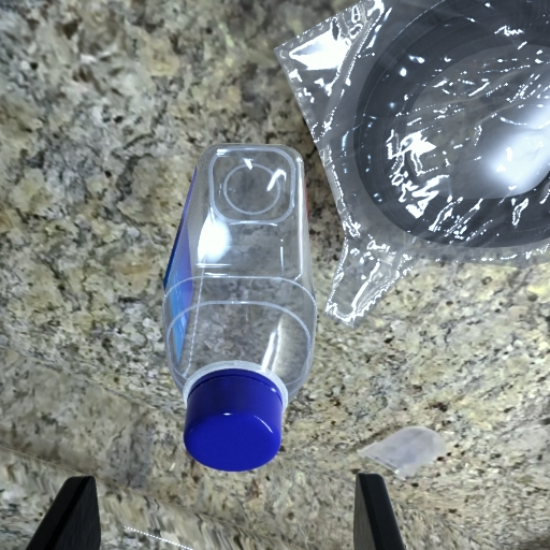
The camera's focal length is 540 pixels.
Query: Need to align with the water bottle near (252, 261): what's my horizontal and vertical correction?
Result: 0.004 meters right / 0.041 meters up
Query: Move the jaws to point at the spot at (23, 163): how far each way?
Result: 0.131 meters left / 0.068 meters up
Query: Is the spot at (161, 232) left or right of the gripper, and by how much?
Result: 0.058 meters left
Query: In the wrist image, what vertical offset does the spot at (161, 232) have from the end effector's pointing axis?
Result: 0.026 meters up
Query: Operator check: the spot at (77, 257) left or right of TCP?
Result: left
